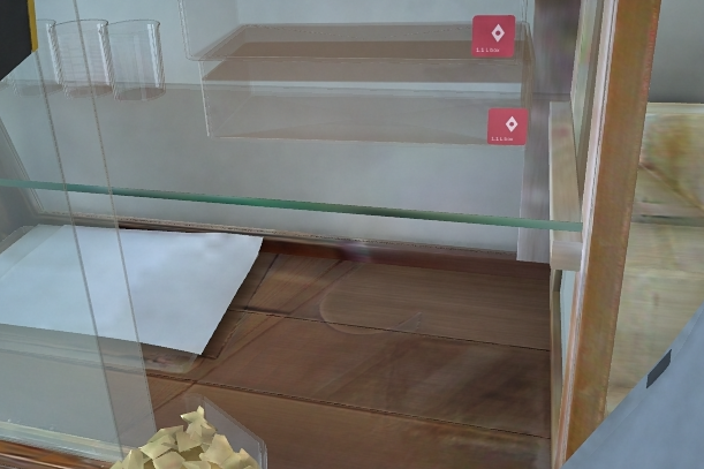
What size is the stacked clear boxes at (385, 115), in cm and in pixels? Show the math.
Physical span ≈ 19.3 cm
Edge pixels: (205, 115), (531, 116)
Span in pixels = √((531 − 205)² + (116 − 115)²) = 326 px
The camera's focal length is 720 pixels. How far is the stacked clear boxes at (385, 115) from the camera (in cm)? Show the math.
Depth = focal length × physical span ÷ span in pixels = 720 × 19.3 ÷ 326 = 42.6 cm
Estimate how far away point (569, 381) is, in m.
0.350
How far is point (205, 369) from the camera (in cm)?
54.7
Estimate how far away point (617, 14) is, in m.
0.259
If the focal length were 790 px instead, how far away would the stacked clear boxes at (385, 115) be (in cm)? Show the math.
Depth = focal length × physical span ÷ span in pixels = 790 × 19.3 ÷ 326 = 46.8 cm
